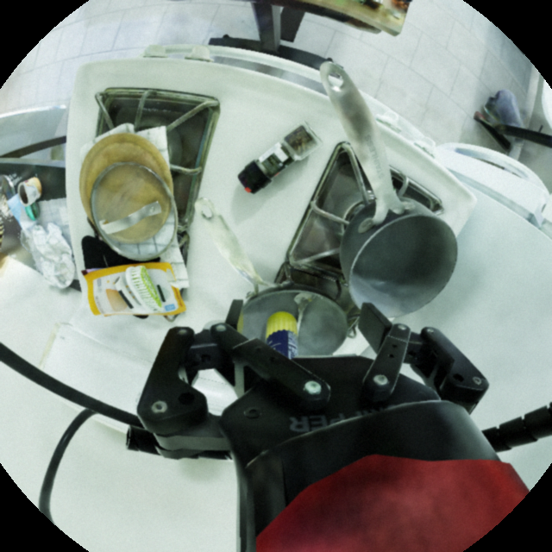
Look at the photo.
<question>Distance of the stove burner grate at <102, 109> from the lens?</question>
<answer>20.4 cm.</answer>
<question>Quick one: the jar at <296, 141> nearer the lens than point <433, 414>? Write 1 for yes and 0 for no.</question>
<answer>0</answer>
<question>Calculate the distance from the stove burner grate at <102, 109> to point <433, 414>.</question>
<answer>43.1 cm.</answer>
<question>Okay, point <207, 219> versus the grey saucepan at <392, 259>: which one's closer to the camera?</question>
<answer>Point <207, 219>.</answer>
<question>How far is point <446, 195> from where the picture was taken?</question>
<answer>30.9 cm.</answer>
